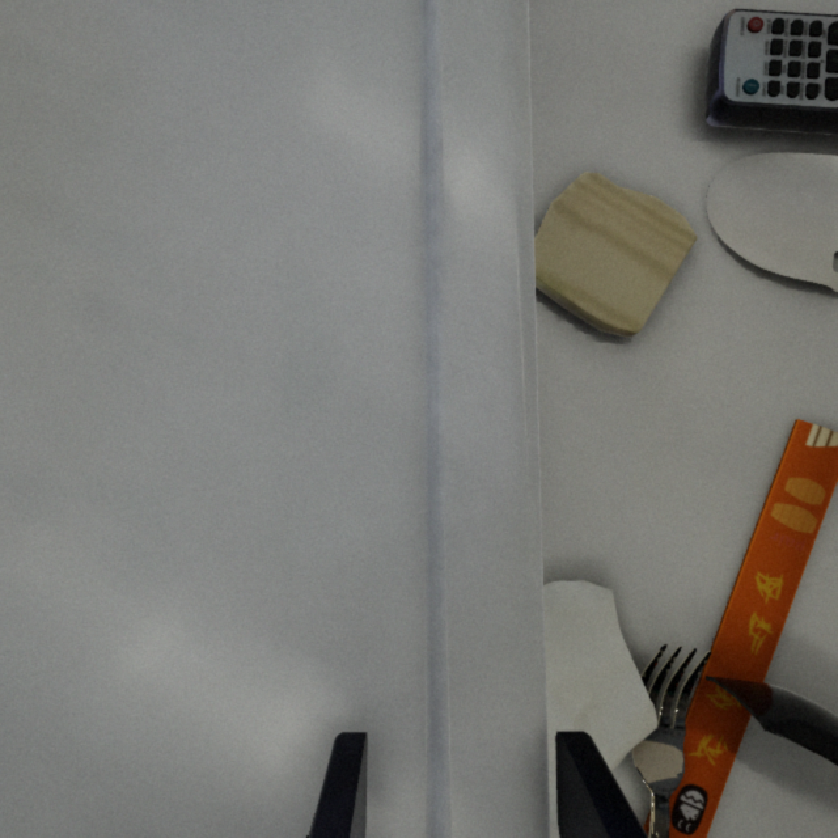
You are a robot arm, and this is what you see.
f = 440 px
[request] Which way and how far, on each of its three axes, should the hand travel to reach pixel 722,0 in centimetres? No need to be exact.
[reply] Right 15 cm, up 30 cm, forward 13 cm
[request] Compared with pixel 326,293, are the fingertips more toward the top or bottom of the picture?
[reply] Bottom
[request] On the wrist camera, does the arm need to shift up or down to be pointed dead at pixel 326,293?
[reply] Up
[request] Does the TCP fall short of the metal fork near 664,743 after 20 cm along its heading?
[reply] No
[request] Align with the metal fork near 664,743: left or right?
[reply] Right
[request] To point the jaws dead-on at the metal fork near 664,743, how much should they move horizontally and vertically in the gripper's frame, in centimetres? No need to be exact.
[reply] Right 10 cm, down 7 cm
